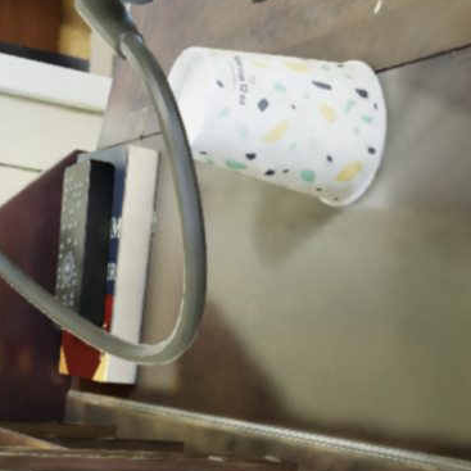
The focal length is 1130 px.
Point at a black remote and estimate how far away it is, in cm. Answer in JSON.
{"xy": [87, 226], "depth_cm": 90.2}
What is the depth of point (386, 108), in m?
0.669
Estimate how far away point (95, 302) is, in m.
0.903
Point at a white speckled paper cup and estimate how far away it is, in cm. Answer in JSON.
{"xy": [340, 140], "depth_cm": 65.3}
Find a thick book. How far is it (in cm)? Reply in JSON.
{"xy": [122, 266], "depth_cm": 90.7}
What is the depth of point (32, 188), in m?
1.016
